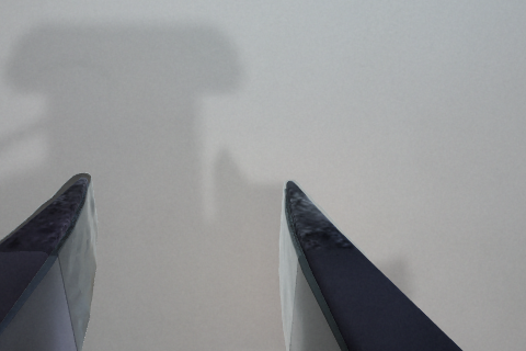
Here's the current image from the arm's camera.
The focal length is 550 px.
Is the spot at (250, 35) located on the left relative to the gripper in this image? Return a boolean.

False

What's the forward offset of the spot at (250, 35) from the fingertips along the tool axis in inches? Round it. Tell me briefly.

About 5 inches along the axis.

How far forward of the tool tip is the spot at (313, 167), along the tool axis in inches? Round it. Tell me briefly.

3 inches or so.

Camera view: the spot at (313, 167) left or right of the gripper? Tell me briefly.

It's right for the spot at (313, 167).

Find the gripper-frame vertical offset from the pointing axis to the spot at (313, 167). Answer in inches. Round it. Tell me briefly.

Shift 2 inches down.

